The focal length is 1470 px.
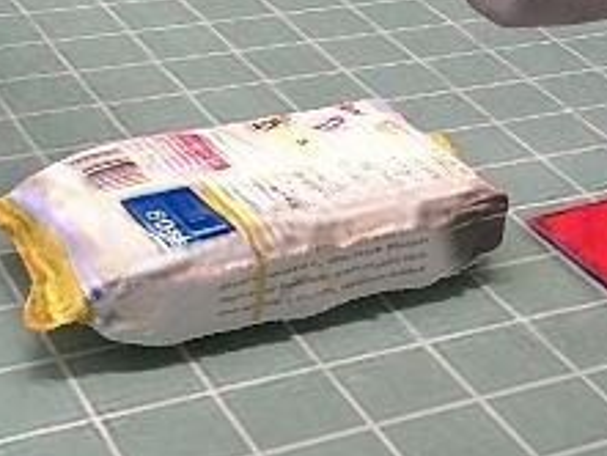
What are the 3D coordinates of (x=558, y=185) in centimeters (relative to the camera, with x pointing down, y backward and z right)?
(-2.0, -72.1, 12.3)

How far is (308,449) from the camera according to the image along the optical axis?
53.0cm

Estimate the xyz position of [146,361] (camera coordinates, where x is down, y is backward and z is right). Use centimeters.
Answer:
(5.1, -56.3, -6.0)

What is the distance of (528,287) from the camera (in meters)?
0.640

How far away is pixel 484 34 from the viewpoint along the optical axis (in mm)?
869

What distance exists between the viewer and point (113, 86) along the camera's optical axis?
0.760 metres

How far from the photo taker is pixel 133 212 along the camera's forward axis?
0.569m

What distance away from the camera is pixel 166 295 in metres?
0.548

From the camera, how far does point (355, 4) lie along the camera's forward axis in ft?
2.913

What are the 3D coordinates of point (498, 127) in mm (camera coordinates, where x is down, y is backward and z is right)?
(-52, -767, 100)

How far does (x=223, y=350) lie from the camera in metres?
0.575

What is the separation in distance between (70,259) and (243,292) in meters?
0.067

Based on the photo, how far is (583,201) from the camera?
2.329ft
